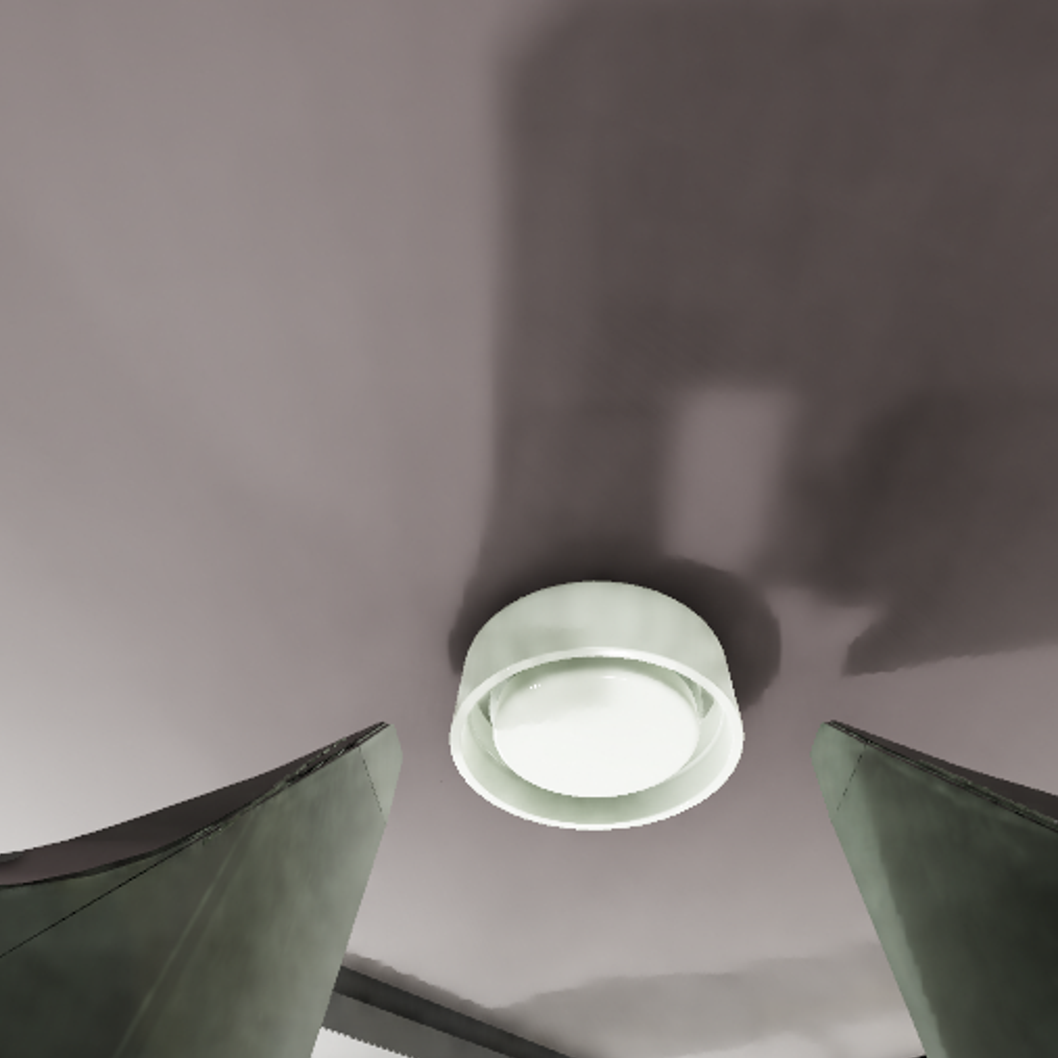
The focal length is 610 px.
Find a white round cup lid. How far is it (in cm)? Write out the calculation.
Pixel: (556, 739)
Opposite edges: (455, 705), (736, 705)
Span in the image = 736 - 455 = 281 px
Real span ≈ 5.4 cm
Depth = focal length × real span / span in the image = 610 × 5.4 / 281 = 11.7 cm
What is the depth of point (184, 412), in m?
0.11
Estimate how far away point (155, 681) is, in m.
0.14
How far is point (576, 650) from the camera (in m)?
0.11
